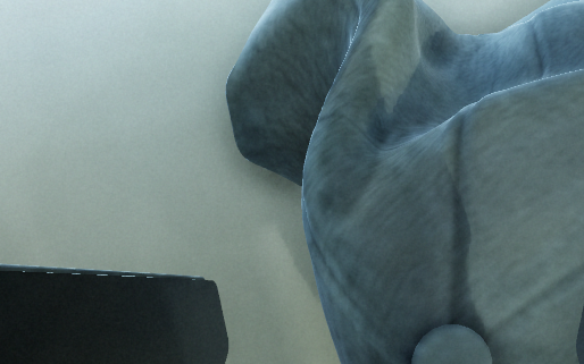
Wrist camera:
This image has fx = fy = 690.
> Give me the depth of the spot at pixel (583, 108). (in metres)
0.128
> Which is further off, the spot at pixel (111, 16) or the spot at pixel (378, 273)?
spot at pixel (111, 16)
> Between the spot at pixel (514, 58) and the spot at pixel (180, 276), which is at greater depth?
spot at pixel (514, 58)
